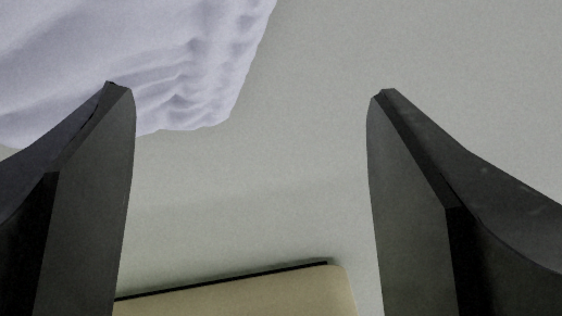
How far off is point <135, 25> from whoever took this picture? Give it in m.
0.229

How far does point <439, 299> lie from the point of view of this shot? Give it in m.
0.095

Am I right that point <64, 294> is closer to the camera than point <122, 222>, or not?
yes

Tell me if point <32, 244> is nearer to the camera than 0.05 metres.
no

how far away is point <469, 198> from the camera in this shot
Give it in m.
0.092

What's the z-distance of point <470, 265> from the camera? Give it in m.
0.088

Now find how far point <439, 299> is from point <135, 25>. Give it in m.
0.163

